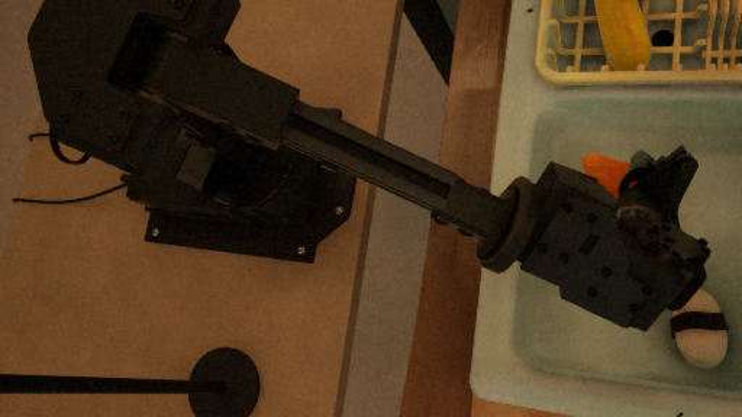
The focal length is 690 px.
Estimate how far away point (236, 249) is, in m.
0.694
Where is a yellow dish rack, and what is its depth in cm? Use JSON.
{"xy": [726, 78], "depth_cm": 47.0}
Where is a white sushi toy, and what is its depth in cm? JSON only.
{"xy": [702, 345], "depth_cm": 46.5}
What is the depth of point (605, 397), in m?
0.454
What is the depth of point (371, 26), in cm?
71.1
